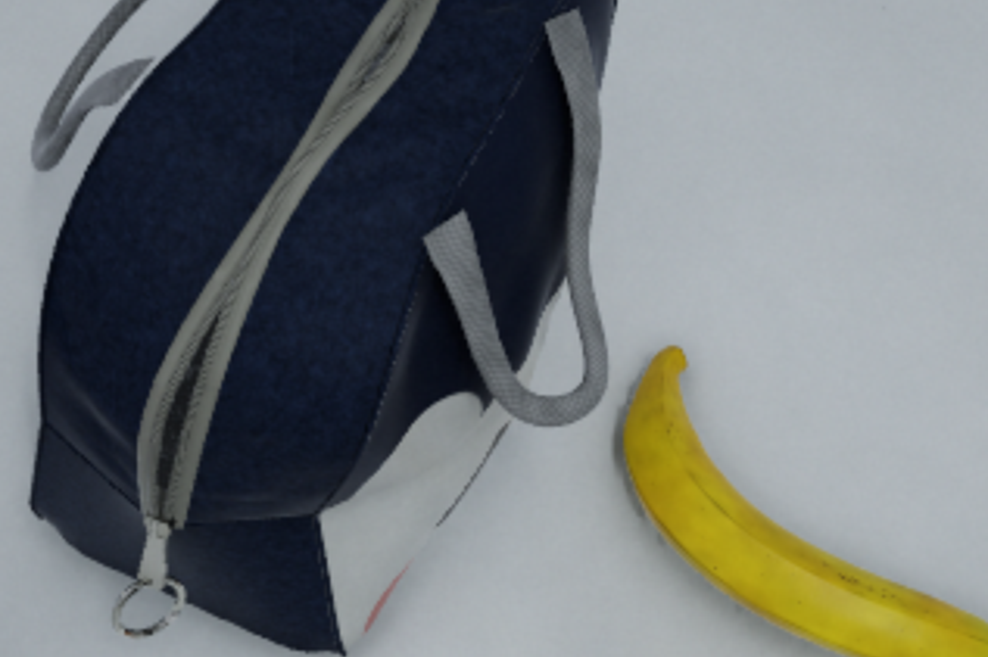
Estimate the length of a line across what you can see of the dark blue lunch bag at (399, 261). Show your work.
Actual size ≈ 17.5 cm
Edge pixels: (59, 232), (591, 278)
Apparent size = √((591 - 59)² + (278 - 232)²) = 534 px
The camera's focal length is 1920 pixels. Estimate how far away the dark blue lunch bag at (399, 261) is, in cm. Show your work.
Distance from the camera = focal length × actual size / apparent size = 1920 × 17.5 / 534 = 62.9 cm
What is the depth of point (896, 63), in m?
0.947
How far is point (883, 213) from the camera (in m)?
0.893
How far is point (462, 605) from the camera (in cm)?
74.6
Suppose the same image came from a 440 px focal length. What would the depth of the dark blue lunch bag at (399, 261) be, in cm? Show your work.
Distance from the camera = focal length × actual size / apparent size = 440 × 17.5 / 534 = 14.4 cm
